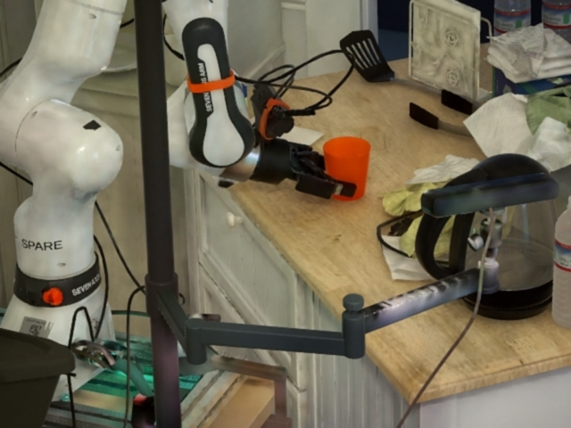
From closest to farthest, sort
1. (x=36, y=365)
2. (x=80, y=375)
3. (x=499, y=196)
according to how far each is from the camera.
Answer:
(x=499, y=196) → (x=36, y=365) → (x=80, y=375)

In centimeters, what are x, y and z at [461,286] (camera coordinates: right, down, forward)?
(21.6, 8.9, 273.7)

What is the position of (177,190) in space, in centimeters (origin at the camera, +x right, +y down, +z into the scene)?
(-20.3, -4.5, 421.0)

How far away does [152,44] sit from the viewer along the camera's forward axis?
104.83 inches

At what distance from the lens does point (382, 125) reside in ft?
12.491

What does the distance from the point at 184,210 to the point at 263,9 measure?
40.9 centimetres

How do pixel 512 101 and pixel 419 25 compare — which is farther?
pixel 419 25

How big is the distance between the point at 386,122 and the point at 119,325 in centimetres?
87.1

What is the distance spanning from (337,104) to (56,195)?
37.52 inches

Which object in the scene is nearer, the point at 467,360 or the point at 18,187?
the point at 467,360

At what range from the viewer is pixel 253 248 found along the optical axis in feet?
12.002

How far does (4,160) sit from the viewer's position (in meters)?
3.095

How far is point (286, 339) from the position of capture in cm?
266.4

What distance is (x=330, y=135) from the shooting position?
12.386ft

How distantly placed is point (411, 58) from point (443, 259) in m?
0.772

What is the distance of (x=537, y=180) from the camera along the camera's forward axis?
107.61 inches

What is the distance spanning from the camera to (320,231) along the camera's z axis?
3475mm
